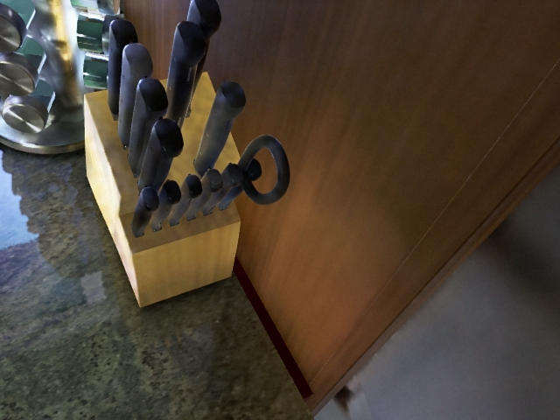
depth from camera for the black knife handle near <150, 201>
(in centimeters)
Answer: 34.3 centimetres
depth from camera for point <149, 209>
(in centimeters)
Answer: 34.5 centimetres
depth from camera for point <86, 87>
(in centimeters)
Answer: 62.6 centimetres
depth from camera for point <197, 129>
(in centimeters)
Answer: 42.0 centimetres
